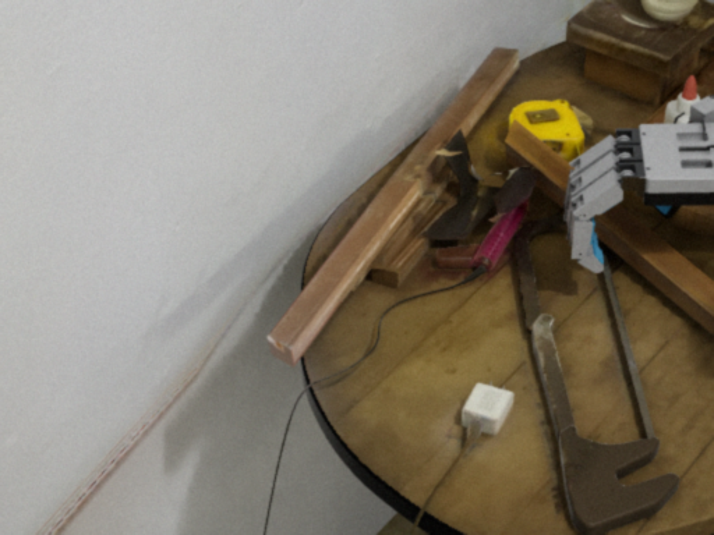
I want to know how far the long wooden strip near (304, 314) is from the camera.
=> 1.8 m
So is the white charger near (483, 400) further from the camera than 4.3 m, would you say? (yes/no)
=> No
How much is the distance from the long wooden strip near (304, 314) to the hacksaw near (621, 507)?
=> 0.4 m
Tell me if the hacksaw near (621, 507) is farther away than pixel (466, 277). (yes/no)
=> No
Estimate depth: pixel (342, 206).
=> 2.1 m
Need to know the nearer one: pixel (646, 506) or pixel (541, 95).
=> Pixel (646, 506)
